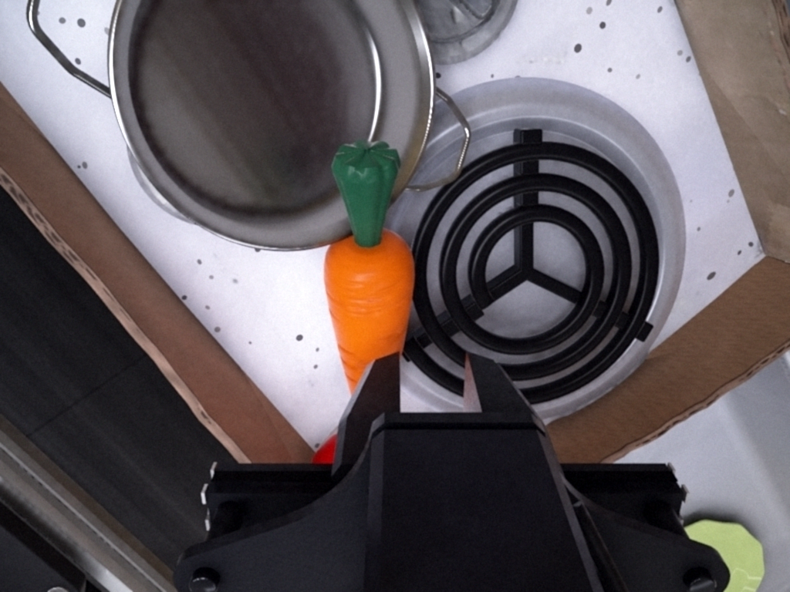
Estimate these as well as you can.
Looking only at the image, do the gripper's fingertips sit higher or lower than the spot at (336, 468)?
The gripper's fingertips are higher in the image.
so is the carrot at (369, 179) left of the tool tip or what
yes
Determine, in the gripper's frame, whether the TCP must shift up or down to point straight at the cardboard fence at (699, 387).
To aim directly at the cardboard fence at (699, 387), the end effector must shift, in its own frame, down.
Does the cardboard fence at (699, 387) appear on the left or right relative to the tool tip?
It's right for the cardboard fence at (699, 387).
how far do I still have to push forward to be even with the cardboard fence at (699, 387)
About 0.050 m, forward only.
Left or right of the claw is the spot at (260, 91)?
Hmm, left.
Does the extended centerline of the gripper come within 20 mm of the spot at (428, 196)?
no
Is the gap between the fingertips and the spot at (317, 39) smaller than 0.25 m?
yes
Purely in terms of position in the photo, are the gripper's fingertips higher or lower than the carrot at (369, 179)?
The gripper's fingertips are lower in the photo.
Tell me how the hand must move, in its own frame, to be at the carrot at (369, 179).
Move the gripper 0.017 m to the left, 0.057 m up and 0.015 m forward.
